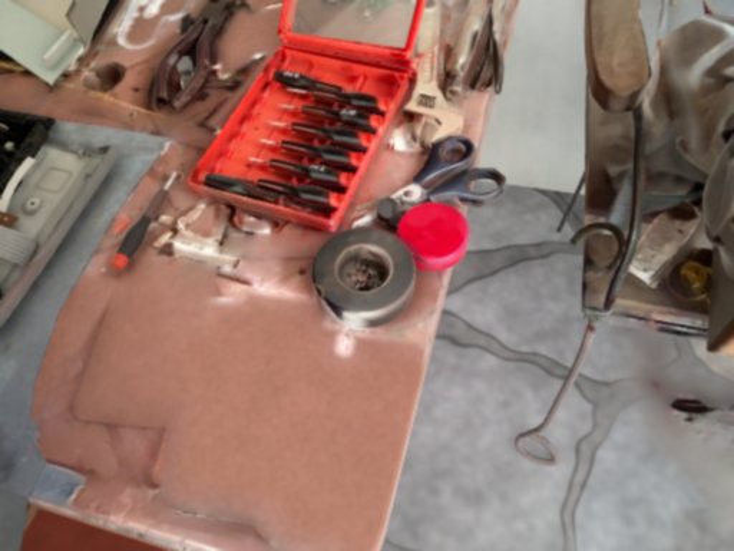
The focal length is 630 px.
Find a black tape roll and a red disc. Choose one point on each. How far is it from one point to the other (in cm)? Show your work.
Black tape roll: at (369, 241), depth ~ 47.9 cm
Red disc: at (440, 223), depth ~ 49.3 cm
Offset across the image ~ 5.9 cm
Depth offset = 49.3 - 47.9 = 1.4 cm
Straight-line distance = sqrt(offset across the image**2 + depth offset**2) = sqrt(5.9**2 + 1.4**2) = 6.1 cm
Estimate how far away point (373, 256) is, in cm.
48.5
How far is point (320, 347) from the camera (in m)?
0.459
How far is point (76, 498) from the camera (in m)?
0.409
